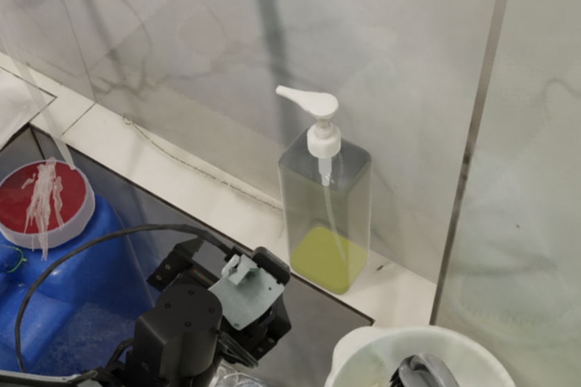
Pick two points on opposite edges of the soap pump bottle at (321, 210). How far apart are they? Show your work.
True size ≈ 9.9 cm
Endpoints: (282, 209), (370, 212)
Size in the image = √((370 − 282)² + (212 − 209)²) = 88 px
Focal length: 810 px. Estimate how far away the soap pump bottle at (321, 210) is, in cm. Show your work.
Depth = focal length × true size ÷ size in the image = 810 × 9.9 ÷ 88 = 91.1 cm
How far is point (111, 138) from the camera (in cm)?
115.7
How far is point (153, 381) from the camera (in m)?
0.69
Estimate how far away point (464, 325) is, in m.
0.89
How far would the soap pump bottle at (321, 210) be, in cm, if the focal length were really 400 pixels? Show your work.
Depth = focal length × true size ÷ size in the image = 400 × 9.9 ÷ 88 = 45.0 cm
